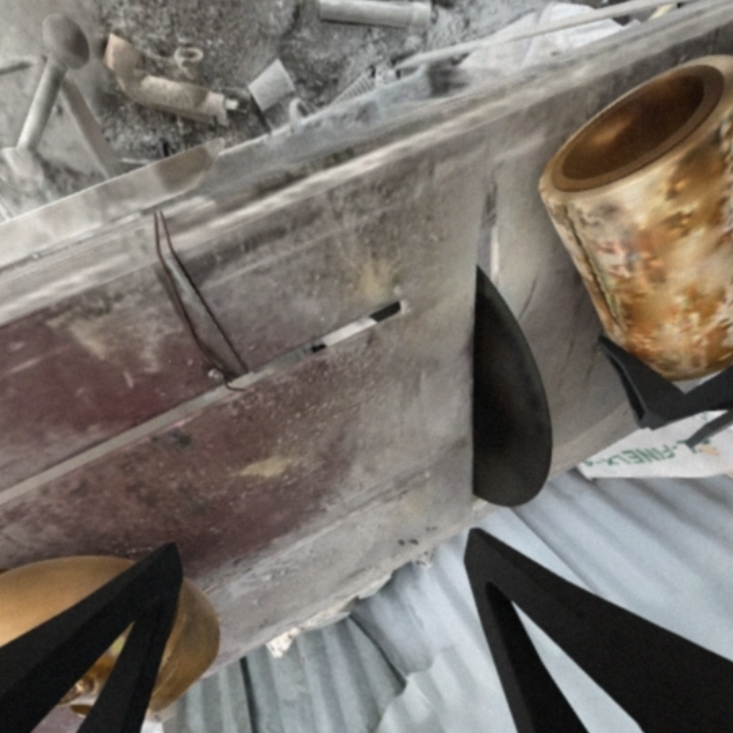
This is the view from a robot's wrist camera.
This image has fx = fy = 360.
What's the distance to pixel <75, 639> from the camera position in cm? Digits only.
=> 5.4
Determine the additional camera distance of pixel <551, 264> over pixel <722, 118>. I need it in cm. Digits only.
=> 11.8
Is the stained pvc tee fitting located at <691, 229> nearer to the point the photo was taken from than pixel <121, 670>?
=> no
